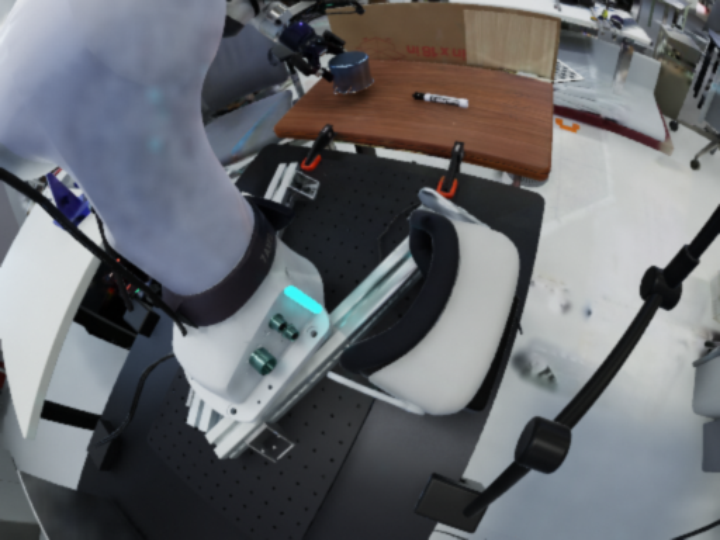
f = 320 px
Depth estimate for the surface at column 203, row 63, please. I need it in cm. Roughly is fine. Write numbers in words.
Eleven centimetres.

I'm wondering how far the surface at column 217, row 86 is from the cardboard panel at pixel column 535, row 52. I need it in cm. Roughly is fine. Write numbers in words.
One hundred forty-one centimetres.

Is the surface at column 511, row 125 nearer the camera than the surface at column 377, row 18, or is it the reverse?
The surface at column 511, row 125.

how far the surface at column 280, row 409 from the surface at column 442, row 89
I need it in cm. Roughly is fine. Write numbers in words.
Sixty-nine centimetres.

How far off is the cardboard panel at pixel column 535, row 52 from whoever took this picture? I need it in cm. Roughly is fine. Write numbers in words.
Fifty-four centimetres.

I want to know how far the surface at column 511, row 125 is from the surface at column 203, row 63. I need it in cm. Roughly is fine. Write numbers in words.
Fifty-seven centimetres.

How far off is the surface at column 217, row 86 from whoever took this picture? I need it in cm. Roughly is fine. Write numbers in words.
One hundred twenty-nine centimetres.

